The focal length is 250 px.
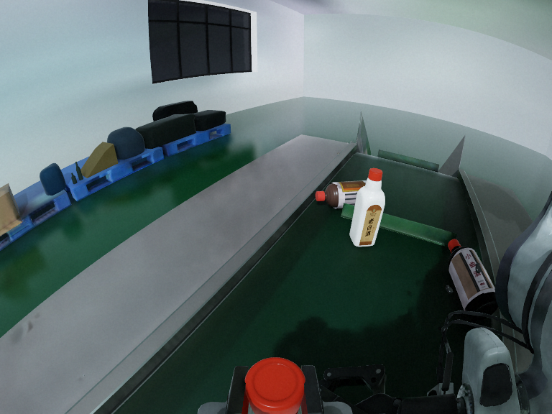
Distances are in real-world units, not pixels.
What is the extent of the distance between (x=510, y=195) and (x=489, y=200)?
0.24 metres

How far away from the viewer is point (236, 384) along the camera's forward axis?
0.09 metres

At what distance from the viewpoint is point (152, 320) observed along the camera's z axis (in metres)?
0.36

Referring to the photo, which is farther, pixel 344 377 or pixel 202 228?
pixel 202 228

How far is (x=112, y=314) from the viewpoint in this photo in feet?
1.19

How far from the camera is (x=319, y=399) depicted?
8.2cm

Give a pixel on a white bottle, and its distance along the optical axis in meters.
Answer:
(369, 205), 0.488 meters

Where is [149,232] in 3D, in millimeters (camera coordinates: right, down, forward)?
(-327, 66, 583)

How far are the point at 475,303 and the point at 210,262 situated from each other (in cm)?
52.3

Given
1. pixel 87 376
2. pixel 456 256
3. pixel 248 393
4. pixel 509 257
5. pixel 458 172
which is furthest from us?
pixel 458 172

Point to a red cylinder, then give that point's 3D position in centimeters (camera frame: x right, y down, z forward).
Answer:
(264, 387), at (-0.5, 8.2, 9.2)

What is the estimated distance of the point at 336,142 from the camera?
118.2cm

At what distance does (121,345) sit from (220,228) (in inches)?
14.07

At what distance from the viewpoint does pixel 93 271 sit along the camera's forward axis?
1.486ft

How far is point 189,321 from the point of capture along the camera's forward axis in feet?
1.18

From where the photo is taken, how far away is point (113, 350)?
29.9 centimetres

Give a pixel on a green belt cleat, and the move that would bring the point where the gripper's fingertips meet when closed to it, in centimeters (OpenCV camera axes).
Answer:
(412, 231), offset (35.3, -3.0, 46.3)

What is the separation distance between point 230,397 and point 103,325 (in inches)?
16.17

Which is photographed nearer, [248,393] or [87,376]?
[248,393]

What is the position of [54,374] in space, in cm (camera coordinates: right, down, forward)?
(-37.5, 28.4, 22.9)
